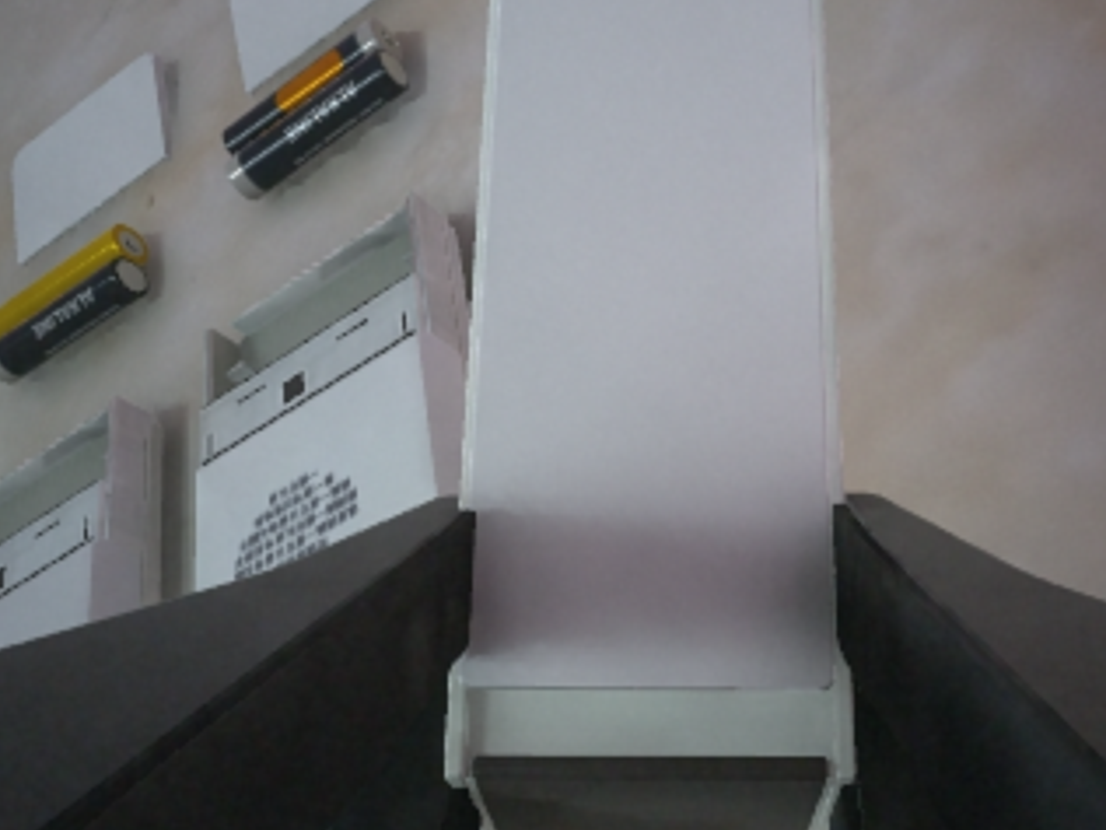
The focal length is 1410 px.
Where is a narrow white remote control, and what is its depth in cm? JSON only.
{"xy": [733, 761], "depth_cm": 9.5}
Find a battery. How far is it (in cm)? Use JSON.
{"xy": [302, 131], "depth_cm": 29.1}
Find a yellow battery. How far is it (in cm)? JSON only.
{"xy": [50, 288], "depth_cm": 31.9}
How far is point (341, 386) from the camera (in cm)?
23.4
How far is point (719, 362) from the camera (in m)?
0.10
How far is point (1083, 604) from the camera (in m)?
0.07
